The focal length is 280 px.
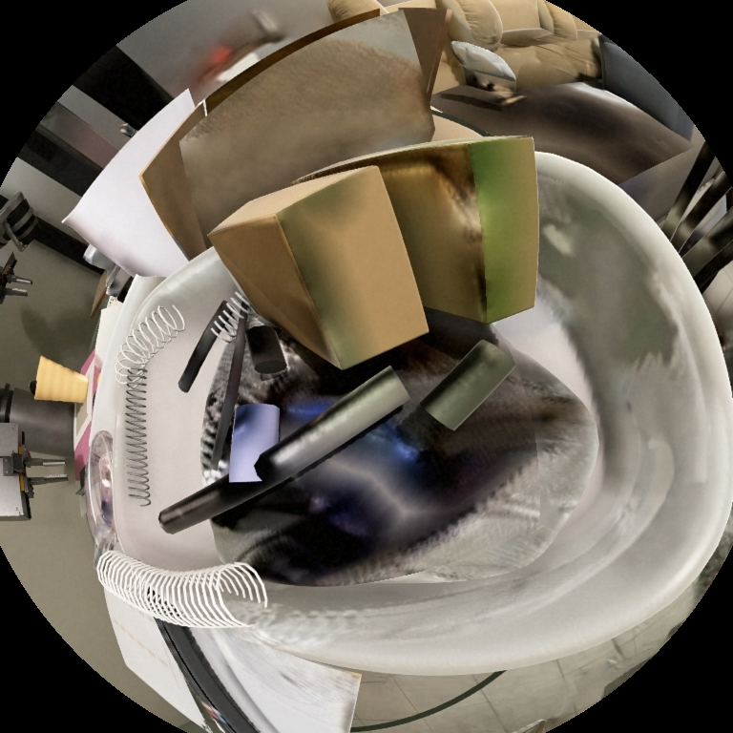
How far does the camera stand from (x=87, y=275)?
0.745m

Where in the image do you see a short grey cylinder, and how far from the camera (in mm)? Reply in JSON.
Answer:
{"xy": [460, 401], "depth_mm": 75}

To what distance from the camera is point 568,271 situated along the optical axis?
115 mm

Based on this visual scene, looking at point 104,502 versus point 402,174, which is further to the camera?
point 104,502

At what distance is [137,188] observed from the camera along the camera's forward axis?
0.174 metres

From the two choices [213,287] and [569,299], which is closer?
[569,299]

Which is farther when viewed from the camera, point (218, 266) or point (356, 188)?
point (218, 266)

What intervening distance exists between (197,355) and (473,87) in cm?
123.6

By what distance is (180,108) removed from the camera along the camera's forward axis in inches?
5.35

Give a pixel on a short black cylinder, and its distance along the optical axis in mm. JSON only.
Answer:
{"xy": [262, 343], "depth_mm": 122}

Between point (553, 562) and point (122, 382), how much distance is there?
0.286 meters

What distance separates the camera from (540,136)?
471 mm

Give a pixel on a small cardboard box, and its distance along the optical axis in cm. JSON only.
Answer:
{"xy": [394, 250], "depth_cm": 8.1}

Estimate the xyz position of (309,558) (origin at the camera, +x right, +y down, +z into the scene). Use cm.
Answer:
(-2.5, 8.5, 10.2)

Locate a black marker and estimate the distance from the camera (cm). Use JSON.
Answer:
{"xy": [340, 416], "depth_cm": 9.9}

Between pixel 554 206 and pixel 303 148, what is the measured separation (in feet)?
0.429

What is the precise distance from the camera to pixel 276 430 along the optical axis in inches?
4.75

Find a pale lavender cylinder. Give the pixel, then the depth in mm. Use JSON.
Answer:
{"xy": [252, 435], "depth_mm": 109}

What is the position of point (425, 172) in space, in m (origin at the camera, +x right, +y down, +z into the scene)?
(0.018, -0.059, 0.070)

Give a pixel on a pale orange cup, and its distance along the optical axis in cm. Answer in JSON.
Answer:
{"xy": [48, 372], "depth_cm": 30.1}

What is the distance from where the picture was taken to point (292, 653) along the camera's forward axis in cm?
6.9

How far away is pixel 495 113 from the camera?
544mm

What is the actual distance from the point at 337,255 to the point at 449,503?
9.8 cm
